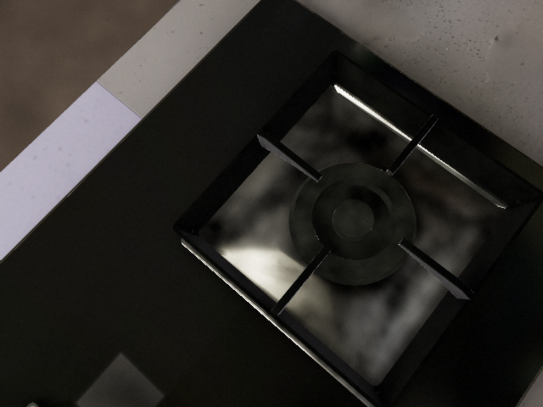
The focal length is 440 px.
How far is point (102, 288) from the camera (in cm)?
40.7
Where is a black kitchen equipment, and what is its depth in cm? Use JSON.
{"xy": [340, 72], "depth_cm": 41.0}
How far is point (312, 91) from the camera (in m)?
0.404
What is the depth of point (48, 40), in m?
1.464
